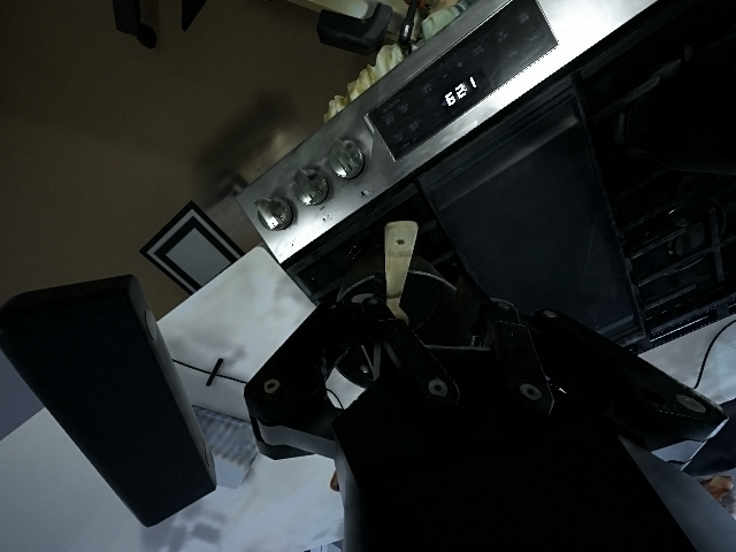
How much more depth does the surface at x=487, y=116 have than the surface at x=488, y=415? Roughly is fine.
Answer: 11 inches
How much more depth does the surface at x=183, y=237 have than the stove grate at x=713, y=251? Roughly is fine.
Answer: 36 inches
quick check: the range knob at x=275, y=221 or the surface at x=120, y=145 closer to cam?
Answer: The range knob at x=275, y=221
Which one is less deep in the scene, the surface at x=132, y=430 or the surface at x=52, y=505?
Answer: The surface at x=132, y=430
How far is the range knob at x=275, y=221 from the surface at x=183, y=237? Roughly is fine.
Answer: 51 inches
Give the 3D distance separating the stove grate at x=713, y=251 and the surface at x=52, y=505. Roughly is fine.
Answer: 66 inches
